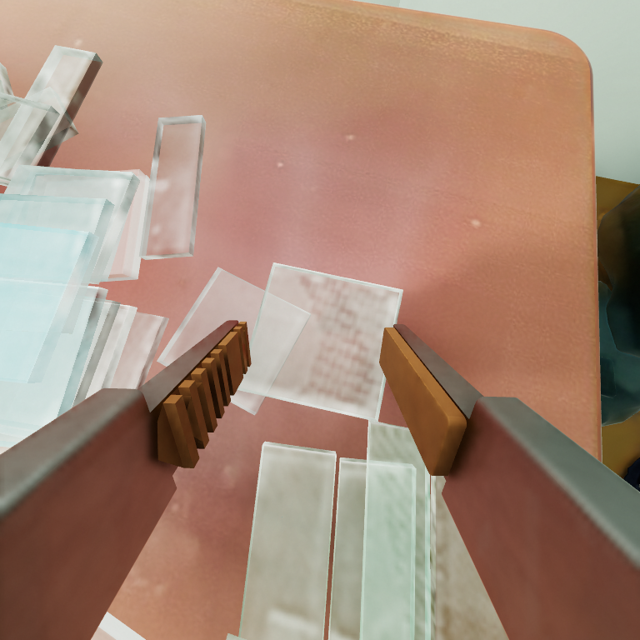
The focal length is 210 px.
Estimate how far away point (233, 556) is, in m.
0.084
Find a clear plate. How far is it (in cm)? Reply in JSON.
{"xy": [122, 199], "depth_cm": 9.2}
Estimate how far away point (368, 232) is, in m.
0.107
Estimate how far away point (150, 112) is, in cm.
11.9
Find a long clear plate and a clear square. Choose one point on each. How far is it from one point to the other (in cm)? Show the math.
Long clear plate: pixel (291, 554), depth ≈ 8.1 cm
Clear square: pixel (337, 333), depth ≈ 7.6 cm
Gap in the image plane ≈ 8.6 cm
Depth gap = 8.1 − 7.6 = 0.5 cm
Straight-line distance = √(gap in the image plane² + depth gap²) = √(8.6² + 0.5²) = 8.6 cm
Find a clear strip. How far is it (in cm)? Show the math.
Position in the image: (178, 140)
Opposite edges: (149, 185), (199, 189)
Size in pixels = √((199 − 149)² + (189 − 185)²) = 50 px
Real size ≈ 2.4 cm
Depth = focal length × real size / size in pixels = 210 × 2.4 / 50 = 10.1 cm
